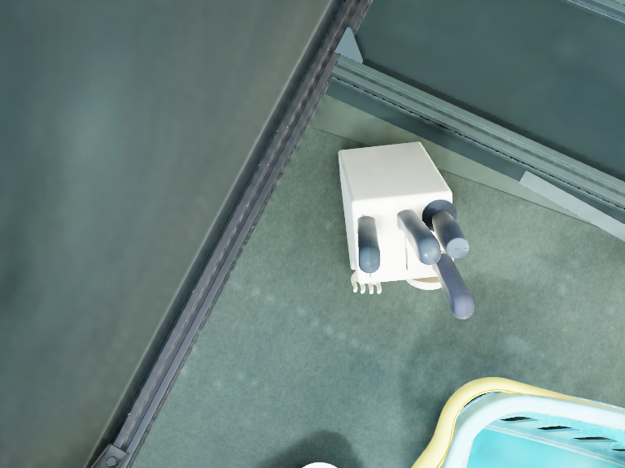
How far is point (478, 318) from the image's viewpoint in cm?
50.2

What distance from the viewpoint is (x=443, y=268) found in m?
0.385

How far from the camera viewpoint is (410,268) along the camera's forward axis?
406 millimetres

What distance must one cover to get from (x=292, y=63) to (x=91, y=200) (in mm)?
267

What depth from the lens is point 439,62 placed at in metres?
0.543

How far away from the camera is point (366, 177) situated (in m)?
0.431

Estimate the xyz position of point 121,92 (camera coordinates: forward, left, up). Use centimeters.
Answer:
(26.1, 8.9, 6.6)

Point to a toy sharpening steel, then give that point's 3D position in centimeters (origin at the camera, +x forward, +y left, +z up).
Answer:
[438,210], at (38.0, -8.5, 1.6)

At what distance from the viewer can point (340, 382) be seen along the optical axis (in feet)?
1.640

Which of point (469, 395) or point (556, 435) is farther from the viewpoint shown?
point (556, 435)

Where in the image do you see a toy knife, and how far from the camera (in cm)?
[369, 264], 34.5 cm

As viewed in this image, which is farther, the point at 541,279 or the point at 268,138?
the point at 268,138

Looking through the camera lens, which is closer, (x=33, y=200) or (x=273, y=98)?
(x=33, y=200)

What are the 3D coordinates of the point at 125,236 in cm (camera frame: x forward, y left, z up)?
(33.5, 11.1, -0.2)

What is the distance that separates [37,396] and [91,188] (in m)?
0.134

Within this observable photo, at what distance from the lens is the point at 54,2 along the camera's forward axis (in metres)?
0.196

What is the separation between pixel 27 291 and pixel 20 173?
0.069 m

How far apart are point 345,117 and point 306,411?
0.275 meters

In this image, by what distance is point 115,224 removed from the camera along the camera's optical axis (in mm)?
316
